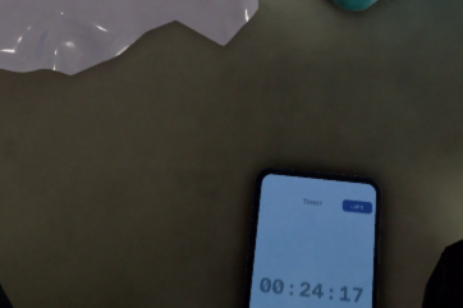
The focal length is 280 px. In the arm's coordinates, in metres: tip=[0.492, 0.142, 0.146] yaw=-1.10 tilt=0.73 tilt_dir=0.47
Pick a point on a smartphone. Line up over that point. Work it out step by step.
Smartphone: pixel (299, 283)
Where the gripper would land: (239, 210)
Offset right in the image ≈ 0.037 m
Offset up in the image ≈ -0.042 m
Image right, in the arm's axes = (cos(yaw), sin(yaw)) = (cos(-1.10), sin(-1.10)) = (0.454, -0.891)
Image up, in the arm's axes = (-sin(yaw), cos(yaw)) = (0.891, 0.454)
Move = offset right · image right + offset up · image up = 0.037 · (0.454, -0.891) + (-0.042) · (0.891, 0.454) = (-0.021, -0.052) m
Goal = tip + move = (0.492, 0.142) + (-0.021, -0.052) = (0.471, 0.090) m
Distance to move = √((-0.021)² + (-0.052)²) = 0.056 m
Lined up to begin with (within 0.02 m)? 0.056 ≥ 0.02, so no
